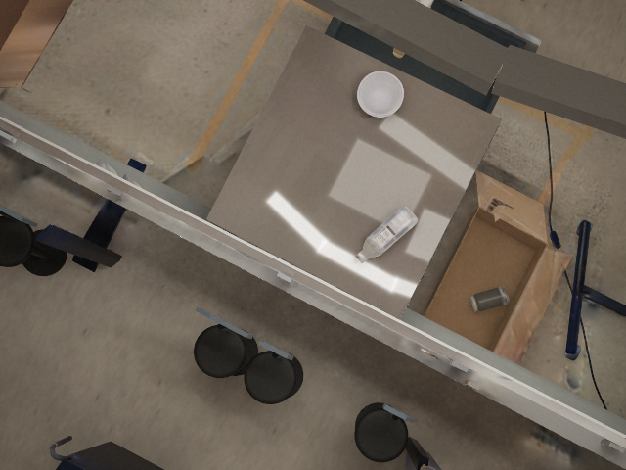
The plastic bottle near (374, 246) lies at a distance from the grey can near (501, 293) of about 0.9 m.
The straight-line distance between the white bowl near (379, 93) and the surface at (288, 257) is 0.5 m.
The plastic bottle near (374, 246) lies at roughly 3.2 m from the camera.
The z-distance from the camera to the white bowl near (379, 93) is 3.3 m.
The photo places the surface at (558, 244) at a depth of 4.0 m.
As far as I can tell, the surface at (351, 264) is 3.2 m from the camera.
